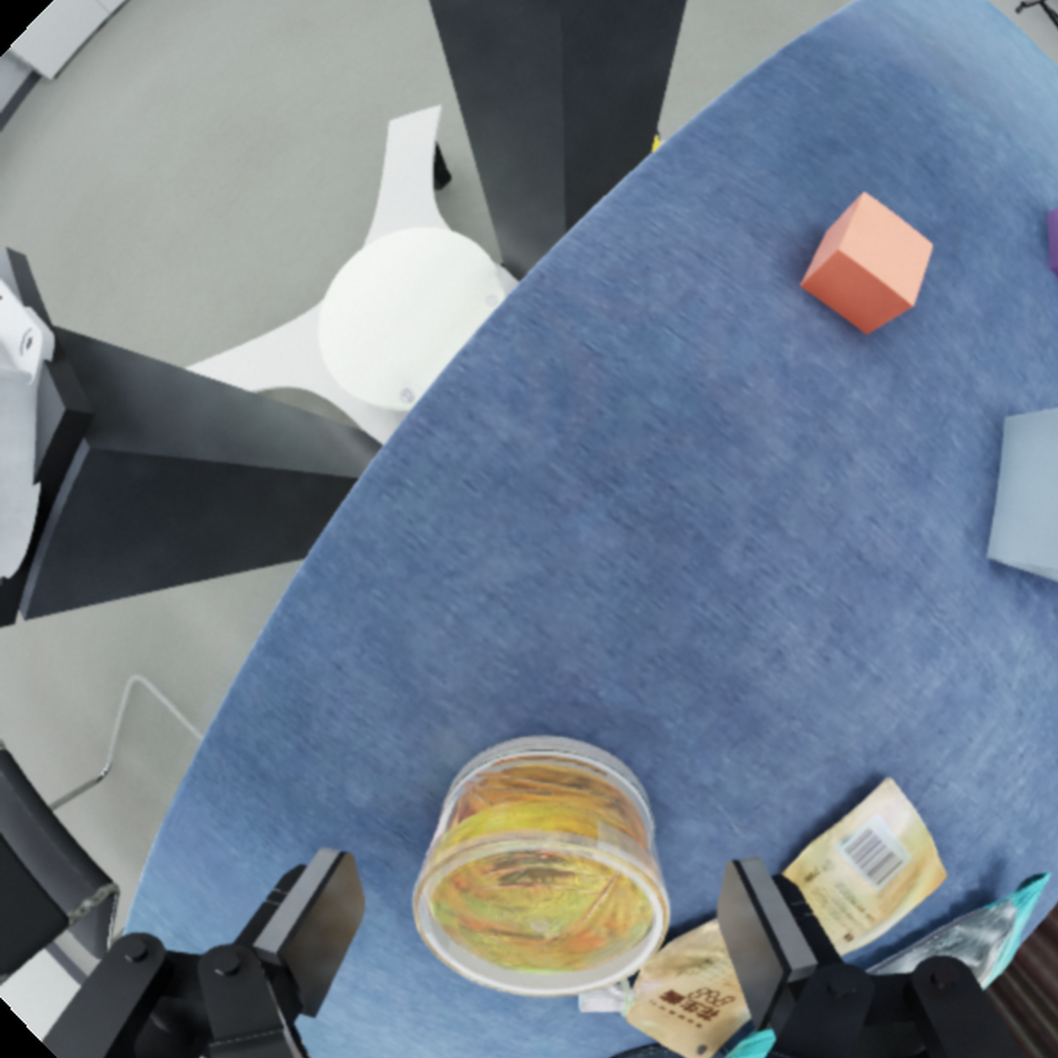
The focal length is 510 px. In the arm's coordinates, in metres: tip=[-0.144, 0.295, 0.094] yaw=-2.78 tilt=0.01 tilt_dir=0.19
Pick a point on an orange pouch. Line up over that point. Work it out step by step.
Orange pouch: at (887, 871)
Where the gripper would land: (549, 751)
Offset right in the image ≈ 0.158 m
Offset up in the image ≈ -0.082 m
Image right, in the arm's axes = (cos(yaw), sin(yaw)) = (cos(-2.78), sin(-2.78)) = (-0.935, -0.354)
Image up, in the arm's axes = (-sin(yaw), cos(yaw)) = (0.354, -0.935)
Move = offset right × image right + offset up × image up = 0.158 × (-0.935, -0.354) + (-0.082) × (0.354, -0.935) = (-0.177, 0.021) m
Goal = tip + move = (-0.144, 0.295) + (-0.177, 0.021) = (-0.321, 0.316) m
Distance to move = √((-0.177)² + 0.021²) = 0.178 m
Lined up before moving (within 0.02 m)? 0.178 ≥ 0.02, so no
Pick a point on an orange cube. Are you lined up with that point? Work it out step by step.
Orange cube: at (866, 244)
Where the gripper would land: (549, 751)
Offset right in the image ≈ 0.113 m
Offset up in the image ≈ 0.182 m
Image right, in the arm's axes = (cos(yaw), sin(yaw)) = (cos(-2.78), sin(-2.78)) = (-0.935, -0.354)
Image up, in the arm's axes = (-sin(yaw), cos(yaw)) = (0.354, -0.935)
Move = offset right × image right + offset up × image up = 0.113 × (-0.935, -0.354) + 0.182 × (0.354, -0.935) = (-0.041, -0.210) m
Goal = tip + move = (-0.144, 0.295) + (-0.041, -0.210) = (-0.185, 0.085) m
Distance to move = √((-0.041)² + (-0.210)²) = 0.214 m
Lined up (within 0.02 m)? 0.214 ≥ 0.02, so no
